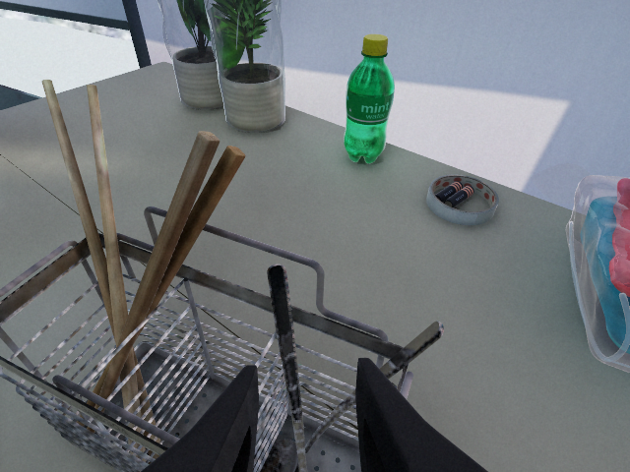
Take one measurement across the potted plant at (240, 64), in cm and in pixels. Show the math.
Actual size: about 10.0 cm
Edges: (216, 66), (284, 63)
Size in the image = sqrt((284 - 216)^2 + (66 - 63)^2) = 68 px
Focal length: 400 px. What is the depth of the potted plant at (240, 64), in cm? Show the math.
Distance = focal length * actual size / size in the image = 400 * 10.0 / 68 = 58.8 cm
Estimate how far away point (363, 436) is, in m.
0.094
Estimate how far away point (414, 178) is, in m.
0.561
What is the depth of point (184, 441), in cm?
6.9
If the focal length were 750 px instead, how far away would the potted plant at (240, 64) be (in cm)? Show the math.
Distance = focal length * actual size / size in the image = 750 * 10.0 / 68 = 110.3 cm
